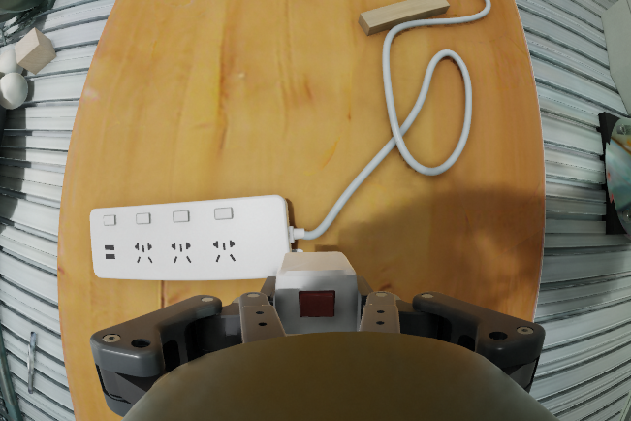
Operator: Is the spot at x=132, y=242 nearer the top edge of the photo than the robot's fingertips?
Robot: yes
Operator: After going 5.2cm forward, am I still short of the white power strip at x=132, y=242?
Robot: yes
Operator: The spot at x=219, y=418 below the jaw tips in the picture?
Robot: yes
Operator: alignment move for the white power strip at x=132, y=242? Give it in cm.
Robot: 17.4cm left; 0.8cm up
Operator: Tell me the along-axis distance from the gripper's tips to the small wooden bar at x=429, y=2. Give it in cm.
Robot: 12.4cm
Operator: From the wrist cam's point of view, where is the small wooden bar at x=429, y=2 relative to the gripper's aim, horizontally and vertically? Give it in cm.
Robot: 14.3cm right; 28.5cm up
